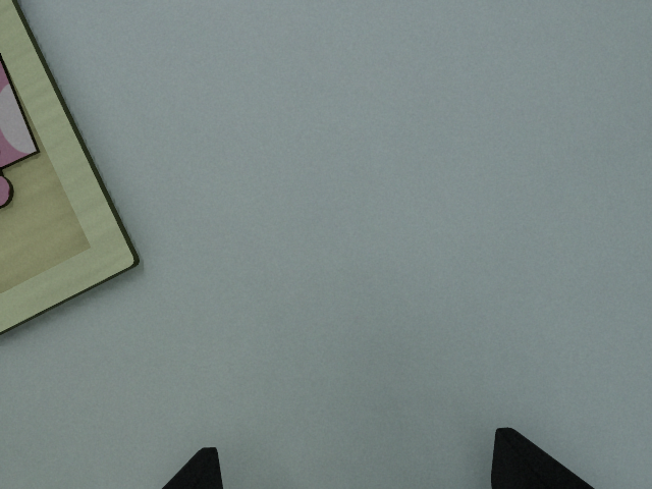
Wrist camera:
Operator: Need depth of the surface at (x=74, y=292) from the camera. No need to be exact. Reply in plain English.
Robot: 15 centimetres from the camera.
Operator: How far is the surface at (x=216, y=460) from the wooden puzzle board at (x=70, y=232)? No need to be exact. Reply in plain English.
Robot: It comes to 8 centimetres.
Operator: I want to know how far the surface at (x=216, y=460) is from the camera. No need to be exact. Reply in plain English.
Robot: Maybe 11 centimetres.
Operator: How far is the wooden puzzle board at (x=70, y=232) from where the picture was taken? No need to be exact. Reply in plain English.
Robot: That's 15 centimetres.
